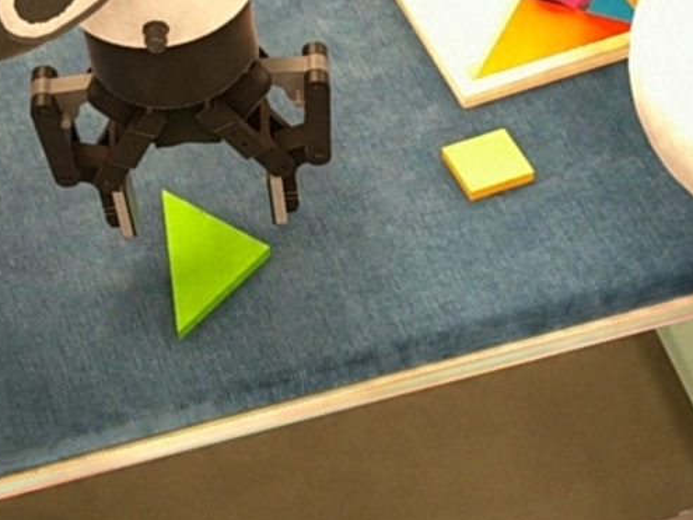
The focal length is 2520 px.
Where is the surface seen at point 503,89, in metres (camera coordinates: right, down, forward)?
(0.081, -0.089, 1.309)

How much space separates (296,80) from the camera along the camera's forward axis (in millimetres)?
1144

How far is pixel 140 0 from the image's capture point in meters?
1.042

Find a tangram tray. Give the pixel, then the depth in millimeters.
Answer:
[466, 24], 1347 millimeters

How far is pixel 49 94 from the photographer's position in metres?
1.142

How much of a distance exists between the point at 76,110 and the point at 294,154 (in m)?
0.105

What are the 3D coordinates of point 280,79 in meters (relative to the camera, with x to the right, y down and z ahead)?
(-0.030, -0.082, 1.143)

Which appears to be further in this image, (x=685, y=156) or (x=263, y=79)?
(x=263, y=79)

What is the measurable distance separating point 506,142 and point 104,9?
297 millimetres

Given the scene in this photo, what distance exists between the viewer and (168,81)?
3.581ft

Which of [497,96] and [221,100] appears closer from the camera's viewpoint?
[221,100]

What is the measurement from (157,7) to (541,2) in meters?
0.354

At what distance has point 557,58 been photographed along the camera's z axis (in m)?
1.318

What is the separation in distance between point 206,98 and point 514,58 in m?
0.262

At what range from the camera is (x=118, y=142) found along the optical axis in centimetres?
116.7

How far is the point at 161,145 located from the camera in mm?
1166

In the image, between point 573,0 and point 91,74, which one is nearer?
point 91,74

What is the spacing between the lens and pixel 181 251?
1241mm
